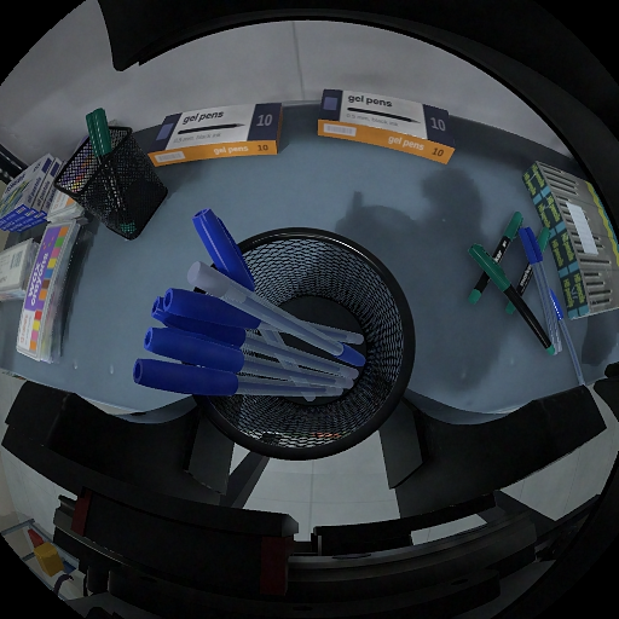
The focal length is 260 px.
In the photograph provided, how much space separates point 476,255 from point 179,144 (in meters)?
0.33

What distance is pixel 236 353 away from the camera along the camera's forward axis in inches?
3.85

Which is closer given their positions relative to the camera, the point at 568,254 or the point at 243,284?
the point at 243,284

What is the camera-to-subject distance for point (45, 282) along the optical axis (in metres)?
0.19

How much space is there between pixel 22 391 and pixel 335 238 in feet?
0.37

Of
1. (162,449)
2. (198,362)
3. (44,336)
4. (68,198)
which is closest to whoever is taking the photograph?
(162,449)

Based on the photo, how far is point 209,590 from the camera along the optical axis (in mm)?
18

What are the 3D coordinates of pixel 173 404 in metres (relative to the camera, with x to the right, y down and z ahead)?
(-0.051, 0.036, 0.086)

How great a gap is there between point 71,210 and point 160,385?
1.051ft

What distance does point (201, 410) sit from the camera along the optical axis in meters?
0.09

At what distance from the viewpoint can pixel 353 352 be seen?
0.16 m

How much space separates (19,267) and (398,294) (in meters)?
0.44

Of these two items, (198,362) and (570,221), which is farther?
(570,221)

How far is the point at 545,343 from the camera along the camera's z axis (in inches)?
7.15

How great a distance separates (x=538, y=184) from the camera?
0.22 m

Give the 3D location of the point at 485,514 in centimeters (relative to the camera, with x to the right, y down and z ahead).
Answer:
(29.5, 34.3, 27.4)

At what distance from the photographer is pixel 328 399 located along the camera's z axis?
17.7cm

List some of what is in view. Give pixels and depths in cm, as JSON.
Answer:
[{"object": "oil pastel box", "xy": [41, 179], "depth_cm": 20.2}, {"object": "blue pen", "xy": [249, 301], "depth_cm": 8.7}, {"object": "crayon case", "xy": [35, 333], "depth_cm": 17.9}, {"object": "round black mesh pen holder", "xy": [334, 311], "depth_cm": 19.3}, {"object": "orange white pen box", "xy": [175, 145], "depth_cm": 23.3}]
